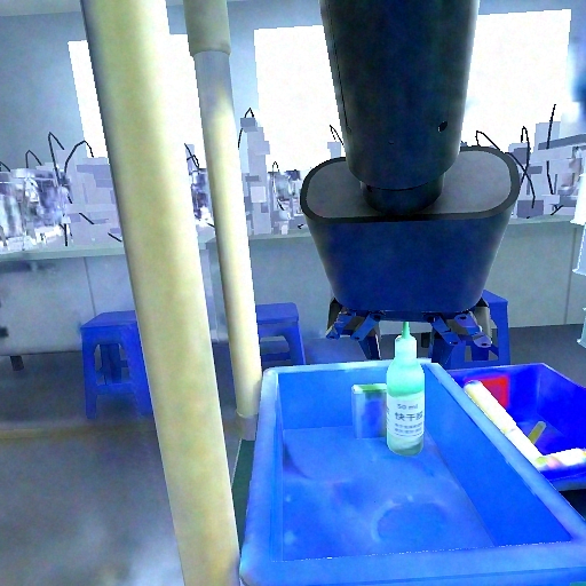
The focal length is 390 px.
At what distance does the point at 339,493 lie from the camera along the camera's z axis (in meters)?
0.336

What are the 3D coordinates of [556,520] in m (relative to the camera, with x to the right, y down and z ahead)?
(0.145, 0.124, 0.215)

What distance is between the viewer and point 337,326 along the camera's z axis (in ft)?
0.984

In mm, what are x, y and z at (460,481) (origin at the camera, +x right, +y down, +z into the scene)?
(144, 161, 336)

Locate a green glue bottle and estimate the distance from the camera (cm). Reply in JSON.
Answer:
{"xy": [404, 385], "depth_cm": 35.8}

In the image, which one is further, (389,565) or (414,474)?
(414,474)

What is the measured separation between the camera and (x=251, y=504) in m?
0.238

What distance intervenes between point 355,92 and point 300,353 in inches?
70.29

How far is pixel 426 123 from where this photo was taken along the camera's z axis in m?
0.130

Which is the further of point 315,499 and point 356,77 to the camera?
point 315,499

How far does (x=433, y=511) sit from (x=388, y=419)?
0.087 metres

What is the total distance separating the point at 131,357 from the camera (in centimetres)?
190.2

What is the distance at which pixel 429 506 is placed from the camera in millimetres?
317

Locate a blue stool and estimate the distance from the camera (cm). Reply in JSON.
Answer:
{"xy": [101, 333], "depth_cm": 188.1}

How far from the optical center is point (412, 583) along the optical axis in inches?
7.34

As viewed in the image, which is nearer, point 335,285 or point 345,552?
point 335,285

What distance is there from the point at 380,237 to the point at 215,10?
270 mm

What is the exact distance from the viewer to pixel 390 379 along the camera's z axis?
367 mm
